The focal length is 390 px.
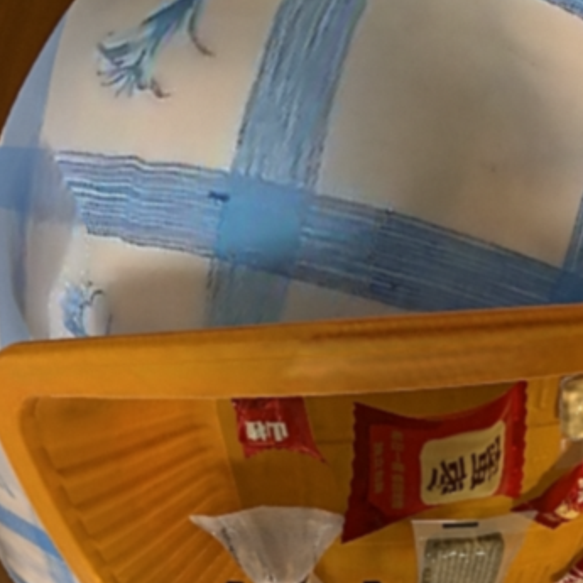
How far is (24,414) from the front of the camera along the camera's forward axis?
8.1cm

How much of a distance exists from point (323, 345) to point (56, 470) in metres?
0.088

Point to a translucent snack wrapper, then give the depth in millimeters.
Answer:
(286,534), 123 millimeters

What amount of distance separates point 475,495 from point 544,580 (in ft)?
0.420

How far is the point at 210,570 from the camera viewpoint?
0.141 m

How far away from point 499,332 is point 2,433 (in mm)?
118

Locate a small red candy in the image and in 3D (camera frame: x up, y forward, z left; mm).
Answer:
(277, 418), at (-40, 119, 4)

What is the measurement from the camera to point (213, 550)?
0.145 m

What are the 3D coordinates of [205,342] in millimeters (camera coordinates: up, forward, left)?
(-8, 64, 14)

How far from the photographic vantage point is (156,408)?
12.3 cm

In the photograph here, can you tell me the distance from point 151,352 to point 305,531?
0.325ft

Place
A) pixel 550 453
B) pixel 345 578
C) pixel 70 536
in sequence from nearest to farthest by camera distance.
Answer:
pixel 70 536
pixel 550 453
pixel 345 578

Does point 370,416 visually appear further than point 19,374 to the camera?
Yes

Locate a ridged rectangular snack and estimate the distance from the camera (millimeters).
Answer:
(467, 572), 124 millimeters

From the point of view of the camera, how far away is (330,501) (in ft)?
0.467

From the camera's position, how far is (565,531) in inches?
5.14

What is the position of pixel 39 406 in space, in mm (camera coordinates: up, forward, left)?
(-28, 84, 65)

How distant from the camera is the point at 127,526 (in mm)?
107

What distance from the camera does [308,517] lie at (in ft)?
0.395

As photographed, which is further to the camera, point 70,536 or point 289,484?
point 289,484
